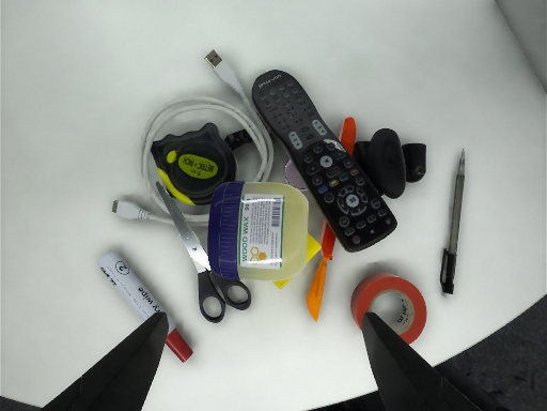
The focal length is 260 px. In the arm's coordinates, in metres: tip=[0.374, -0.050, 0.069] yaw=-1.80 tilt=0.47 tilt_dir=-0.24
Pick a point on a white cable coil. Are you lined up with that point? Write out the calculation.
White cable coil: at (222, 70)
Spot straight below the gripper: (268, 274)
Error right in the image ~ -0.044 m
Error up in the image ~ 0.190 m
Image right, in the arm's axes = (cos(yaw), sin(yaw)) = (cos(-1.80), sin(-1.80)) = (-0.227, -0.974)
Image up, in the arm's axes = (-sin(yaw), cos(yaw)) = (0.974, -0.227)
Move = error right * image right + error up * image up = -0.044 * (-0.227, -0.974) + 0.190 * (0.974, -0.227) = (0.195, 0.000) m
Target = tip + move = (0.374, -0.050) + (0.195, 0.000) = (0.569, -0.050) m
Distance to move = sqrt(0.195**2 + 0.000**2) = 0.195 m
Lined up (within 0.02 m)? 0.195 >= 0.02, so no
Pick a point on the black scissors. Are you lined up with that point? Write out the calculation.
Black scissors: at (197, 247)
Spot straight below the gripper: (268, 274)
Error right in the image ~ -0.066 m
Error up in the image ~ 0.019 m
Image right, in the arm's axes = (cos(yaw), sin(yaw)) = (cos(-1.80), sin(-1.80)) = (-0.227, -0.974)
Image up, in the arm's axes = (-sin(yaw), cos(yaw)) = (0.974, -0.227)
Move = error right * image right + error up * image up = -0.066 * (-0.227, -0.974) + 0.019 * (0.974, -0.227) = (0.033, 0.060) m
Target = tip + move = (0.374, -0.050) + (0.033, 0.060) = (0.407, 0.010) m
Distance to move = sqrt(0.033**2 + 0.060**2) = 0.068 m
Lined up (within 0.02 m)? 0.068 >= 0.02, so no
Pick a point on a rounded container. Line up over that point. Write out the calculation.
Rounded container: at (270, 234)
Spot straight below the gripper: (268, 274)
Error right in the image ~ 0.002 m
Error up in the image ~ 0.034 m
Image right, in the arm's axes = (cos(yaw), sin(yaw)) = (cos(-1.80), sin(-1.80)) = (-0.227, -0.974)
Image up, in the arm's axes = (-sin(yaw), cos(yaw)) = (0.974, -0.227)
Move = error right * image right + error up * image up = 0.002 * (-0.227, -0.974) + 0.034 * (0.974, -0.227) = (0.033, -0.010) m
Target = tip + move = (0.374, -0.050) + (0.033, -0.010) = (0.407, -0.060) m
Distance to move = sqrt(0.033**2 + (-0.010)**2) = 0.034 m
Lined up before moving (within 0.02 m)? 0.034 >= 0.02, so no
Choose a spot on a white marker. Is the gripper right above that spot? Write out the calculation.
White marker: at (144, 298)
Spot straight below the gripper: (268, 274)
Error right in the image ~ -0.117 m
Error up in the image ~ -0.028 m
Image right, in the arm's axes = (cos(yaw), sin(yaw)) = (cos(-1.80), sin(-1.80)) = (-0.227, -0.974)
Image up, in the arm's axes = (-sin(yaw), cos(yaw)) = (0.974, -0.227)
Move = error right * image right + error up * image up = -0.117 * (-0.227, -0.974) + (-0.028) * (0.974, -0.227) = (-0.001, 0.120) m
Target = tip + move = (0.374, -0.050) + (-0.001, 0.120) = (0.373, 0.070) m
Distance to move = sqrt((-0.001)**2 + 0.120**2) = 0.120 m
Lined up (within 0.02 m)? 0.120 >= 0.02, so no
